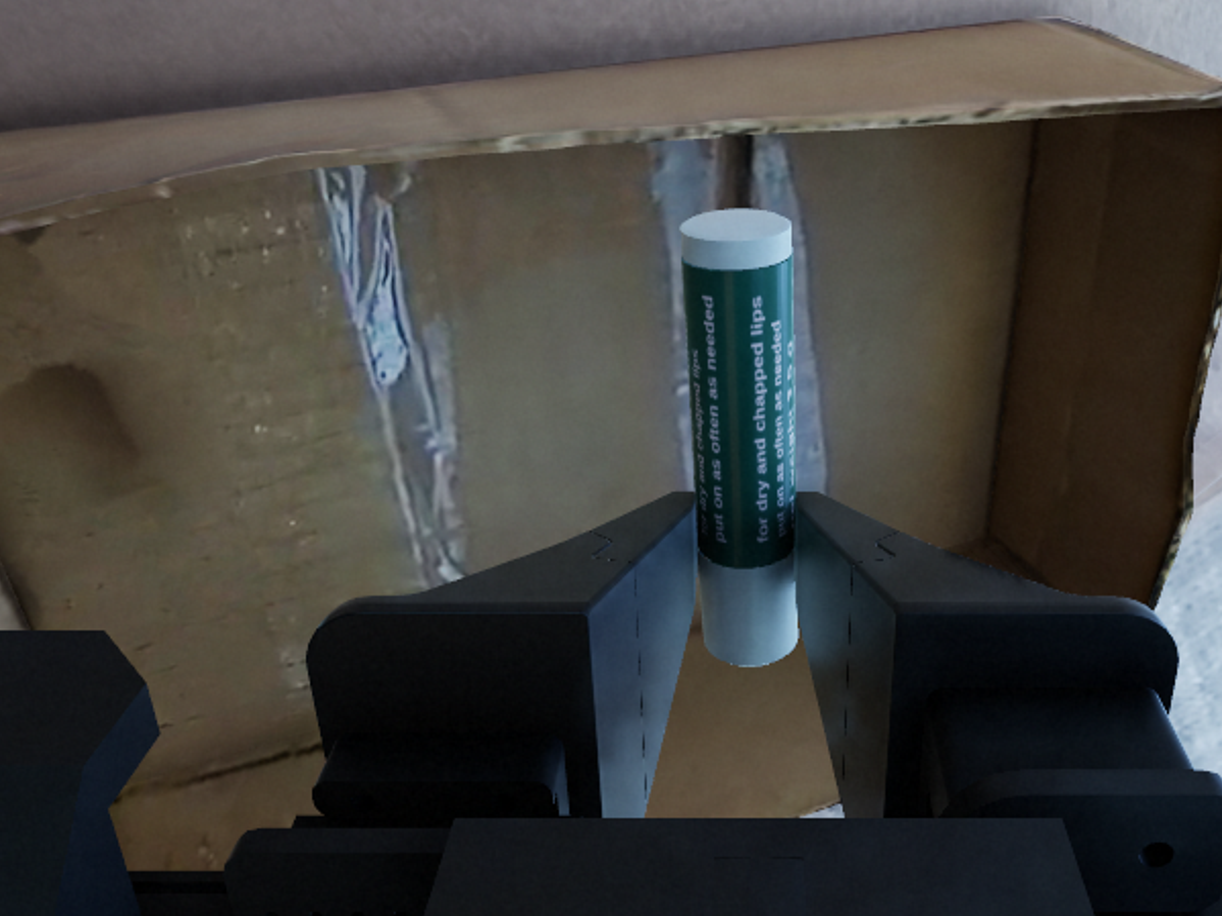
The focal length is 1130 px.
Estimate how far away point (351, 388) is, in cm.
25.3
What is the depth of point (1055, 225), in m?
0.30
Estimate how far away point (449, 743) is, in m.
0.12
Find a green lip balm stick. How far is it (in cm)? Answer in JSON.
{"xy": [757, 317], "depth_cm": 16.0}
